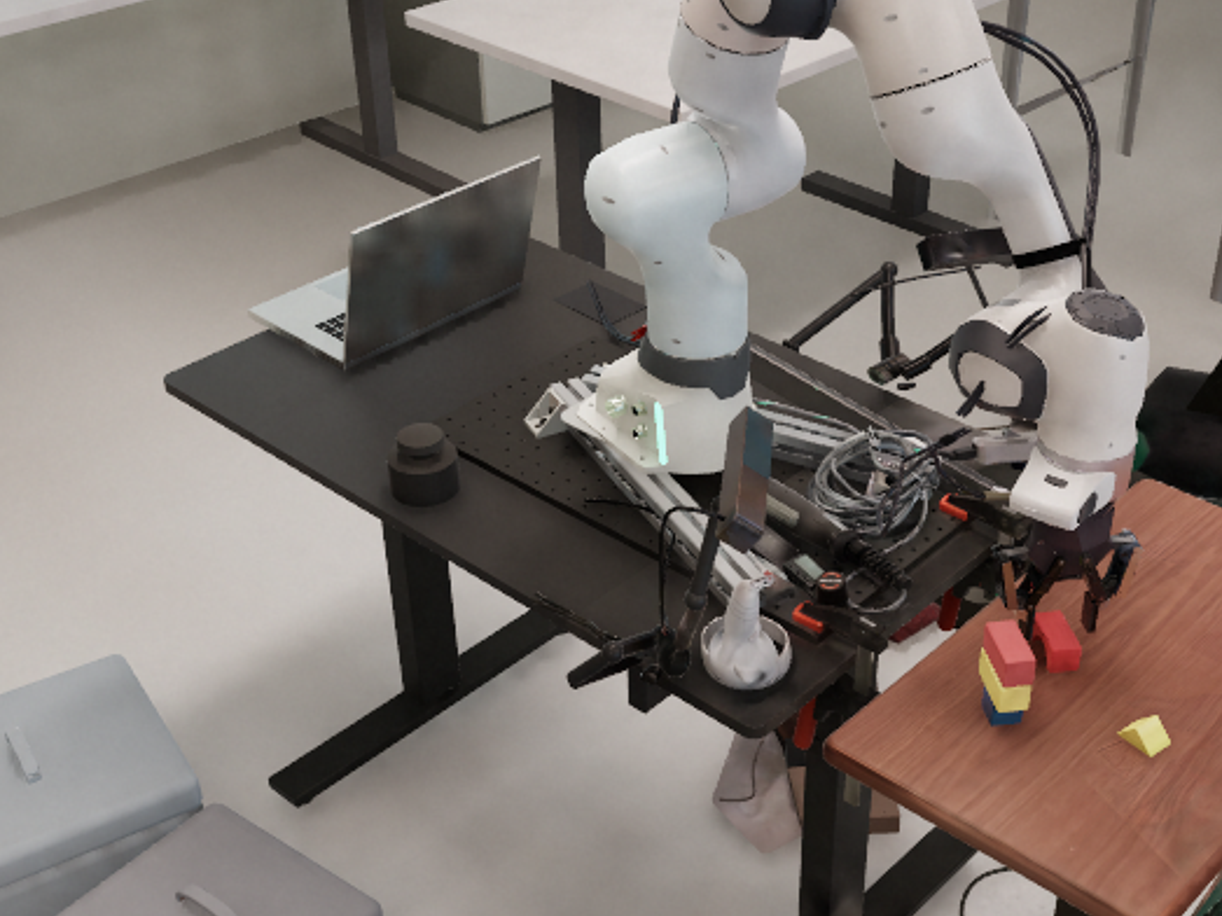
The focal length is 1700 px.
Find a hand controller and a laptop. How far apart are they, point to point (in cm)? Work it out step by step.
Hand controller: pixel (732, 636), depth ≈ 166.2 cm
Laptop: pixel (337, 314), depth ≈ 228.8 cm
Difference in the image plane ≈ 65.2 cm
Depth difference = 228.8 - 166.2 = 62.6 cm
Total distance = √(difference in the image plane² + depth difference²) = √(65.2² + 62.6²) = 90.4 cm
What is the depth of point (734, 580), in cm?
175.8
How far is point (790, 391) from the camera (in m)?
2.152
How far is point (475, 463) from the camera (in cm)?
201.9
